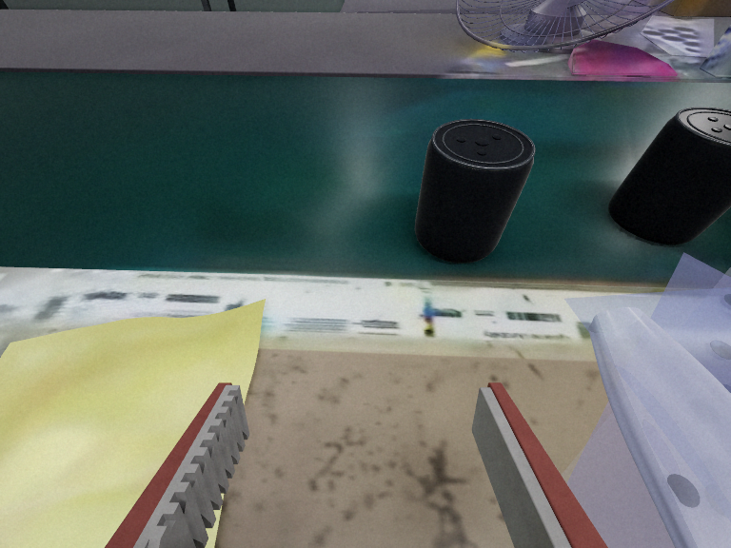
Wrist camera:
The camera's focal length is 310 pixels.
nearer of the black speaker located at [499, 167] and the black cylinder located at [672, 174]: The black speaker.
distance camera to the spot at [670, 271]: 244 mm.
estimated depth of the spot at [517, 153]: 197 mm.
